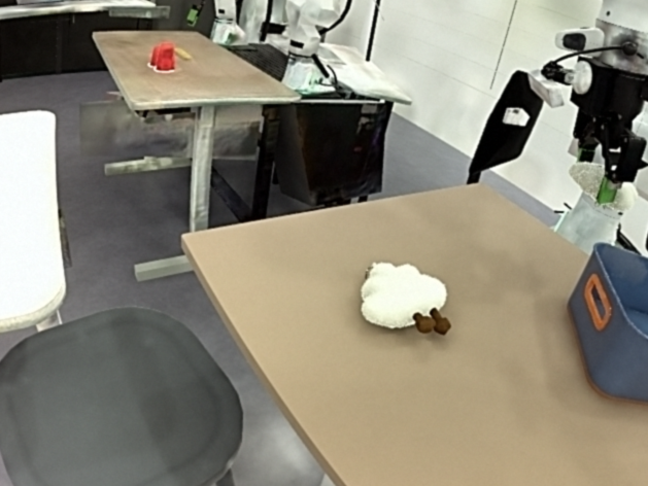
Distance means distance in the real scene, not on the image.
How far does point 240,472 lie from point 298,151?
1.107 m

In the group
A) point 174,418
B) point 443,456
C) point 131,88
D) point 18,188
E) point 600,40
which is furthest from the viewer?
point 131,88

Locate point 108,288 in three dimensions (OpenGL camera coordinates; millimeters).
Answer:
(-846, -186, -1568)

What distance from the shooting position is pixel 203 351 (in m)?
0.575

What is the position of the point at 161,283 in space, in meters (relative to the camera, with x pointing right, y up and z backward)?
(-0.652, -0.166, -1.662)

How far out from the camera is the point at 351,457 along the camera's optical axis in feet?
1.031

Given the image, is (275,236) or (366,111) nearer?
(275,236)

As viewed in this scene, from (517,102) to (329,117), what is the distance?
2.203 ft

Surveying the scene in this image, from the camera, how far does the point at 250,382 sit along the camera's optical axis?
4.520 feet

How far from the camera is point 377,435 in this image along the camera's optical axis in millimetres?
335

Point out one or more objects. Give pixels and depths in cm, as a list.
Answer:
- white cloud plush [393,307]: 42.5 cm
- grey stool [72,430]: 43.4 cm

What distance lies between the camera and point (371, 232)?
59.5 cm

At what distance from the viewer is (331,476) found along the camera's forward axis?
12.18 inches

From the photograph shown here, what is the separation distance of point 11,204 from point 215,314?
3.745ft

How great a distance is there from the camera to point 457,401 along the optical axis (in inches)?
14.81

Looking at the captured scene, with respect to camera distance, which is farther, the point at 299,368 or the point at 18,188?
the point at 18,188

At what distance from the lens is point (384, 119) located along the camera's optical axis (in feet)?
5.489

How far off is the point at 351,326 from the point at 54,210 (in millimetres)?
417
